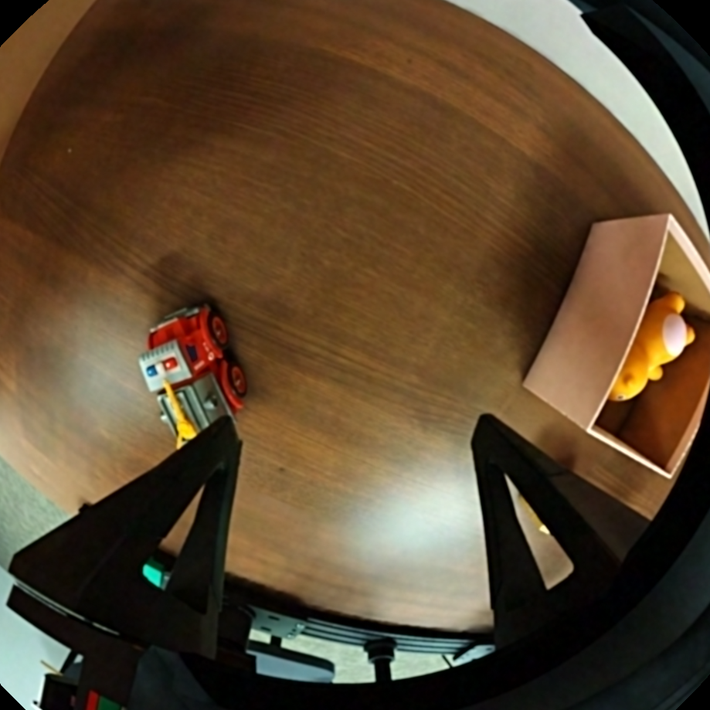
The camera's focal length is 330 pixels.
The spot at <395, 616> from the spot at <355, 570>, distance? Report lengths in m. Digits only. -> 0.137
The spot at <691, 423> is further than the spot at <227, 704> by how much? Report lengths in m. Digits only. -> 0.195
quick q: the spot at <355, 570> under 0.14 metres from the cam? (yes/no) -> No
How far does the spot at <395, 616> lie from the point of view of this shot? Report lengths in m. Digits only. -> 0.364
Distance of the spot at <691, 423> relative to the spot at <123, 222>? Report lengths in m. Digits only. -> 0.597
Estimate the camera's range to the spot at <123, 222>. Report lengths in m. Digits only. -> 0.232
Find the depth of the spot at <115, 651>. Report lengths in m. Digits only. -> 0.022
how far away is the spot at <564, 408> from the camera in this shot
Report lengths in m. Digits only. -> 0.215
